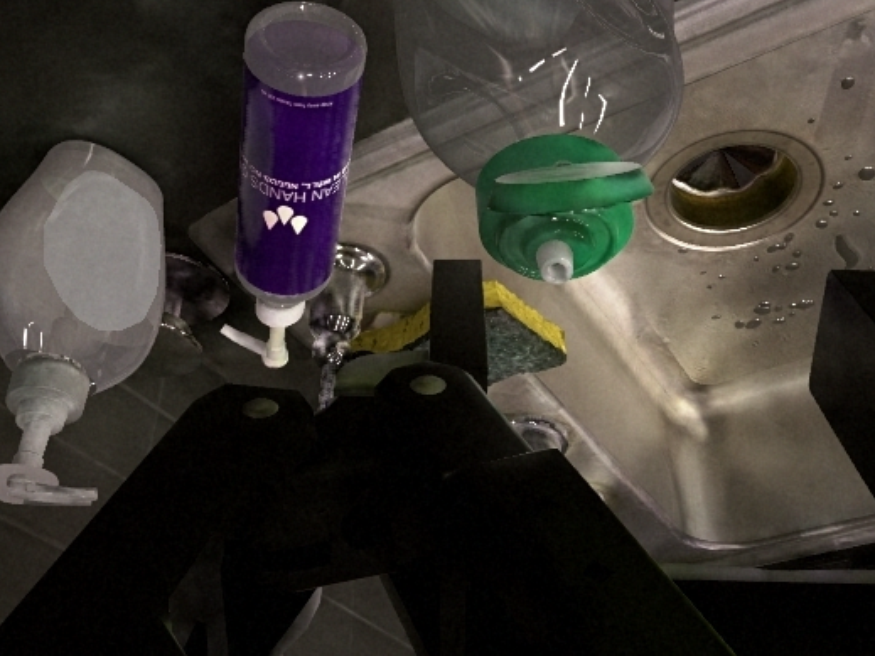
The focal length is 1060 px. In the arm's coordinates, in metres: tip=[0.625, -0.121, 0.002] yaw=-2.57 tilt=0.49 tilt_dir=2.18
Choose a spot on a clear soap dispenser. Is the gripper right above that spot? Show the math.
Clear soap dispenser: at (95, 250)
Spot straight below the gripper: (606, 88)
Error right in the image ≈ -0.178 m
Error up in the image ≈ -0.214 m
Image right, in the arm's axes = (cos(yaw), sin(yaw)) = (cos(-2.57), sin(-2.57)) = (-0.841, -0.541)
Image up, in the arm's axes = (-sin(yaw), cos(yaw)) = (0.541, -0.841)
Move = error right · image right + error up · image up = -0.178 · (-0.841, -0.541) + (-0.214) · (0.541, -0.841) = (0.034, 0.276) m
Goal = tip + move = (0.625, -0.121) + (0.034, 0.276) = (0.659, 0.155) m
Length of the move = √(0.034² + 0.276²) = 0.278 m
Lined up (within 0.02 m)? 0.278 ≥ 0.02, so no
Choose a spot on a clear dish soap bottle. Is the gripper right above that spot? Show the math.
Clear dish soap bottle: at (533, 58)
Spot straight below the gripper: (606, 88)
Error right in the image ≈ -0.014 m
Error up in the image ≈ 0.006 m
Image right, in the arm's axes = (cos(yaw), sin(yaw)) = (cos(-2.57), sin(-2.57)) = (-0.841, -0.541)
Image up, in the arm's axes = (-sin(yaw), cos(yaw)) = (0.541, -0.841)
Move = error right · image right + error up · image up = -0.014 · (-0.841, -0.541) + 0.006 · (0.541, -0.841) = (0.015, 0.003) m
Goal = tip + move = (0.625, -0.121) + (0.015, 0.003) = (0.640, -0.118) m
Length of the move = √(0.015² + 0.003²) = 0.015 m
Lined up (within 0.02 m)? 0.015 < 0.02, so yes
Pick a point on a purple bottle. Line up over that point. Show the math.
Purple bottle: at (319, 96)
Spot straight below the gripper: (606, 88)
Error right in the image ≈ -0.077 m
Error up in the image ≈ -0.136 m
Image right, in the arm's axes = (cos(yaw), sin(yaw)) = (cos(-2.57), sin(-2.57)) = (-0.841, -0.541)
Image up, in the arm's axes = (-sin(yaw), cos(yaw)) = (0.541, -0.841)
Move = error right · image right + error up · image up = -0.077 · (-0.841, -0.541) + (-0.136) · (0.541, -0.841) = (-0.009, 0.156) m
Goal = tip + move = (0.625, -0.121) + (-0.009, 0.156) = (0.616, 0.035) m
Length of the move = √((-0.009)² + 0.156²) = 0.156 m
Lined up before the move (within 0.02 m)? 0.156 ≥ 0.02, so no
